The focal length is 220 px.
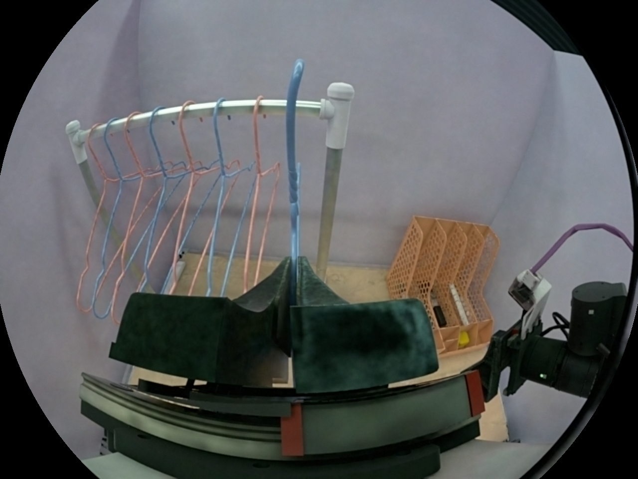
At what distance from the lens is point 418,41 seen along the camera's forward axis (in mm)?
341

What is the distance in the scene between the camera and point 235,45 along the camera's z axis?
35.7 cm

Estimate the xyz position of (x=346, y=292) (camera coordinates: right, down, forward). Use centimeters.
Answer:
(8.8, 17.3, 71.3)

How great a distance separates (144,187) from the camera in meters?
0.53

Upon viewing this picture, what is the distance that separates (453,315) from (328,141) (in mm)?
614

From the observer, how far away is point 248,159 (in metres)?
0.56

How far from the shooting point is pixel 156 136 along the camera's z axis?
1.607 feet

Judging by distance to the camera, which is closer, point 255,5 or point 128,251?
point 255,5

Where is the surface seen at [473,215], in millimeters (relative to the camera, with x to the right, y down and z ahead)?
(554, -85, 668)

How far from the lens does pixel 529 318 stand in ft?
0.52

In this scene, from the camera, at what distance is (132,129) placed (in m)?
0.42

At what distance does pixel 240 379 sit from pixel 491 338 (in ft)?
0.90

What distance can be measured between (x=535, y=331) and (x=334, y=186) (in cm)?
33.6

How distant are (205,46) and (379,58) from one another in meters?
0.41

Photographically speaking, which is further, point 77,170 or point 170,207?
point 170,207

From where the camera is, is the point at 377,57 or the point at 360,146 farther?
the point at 360,146

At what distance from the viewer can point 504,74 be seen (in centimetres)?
34.3
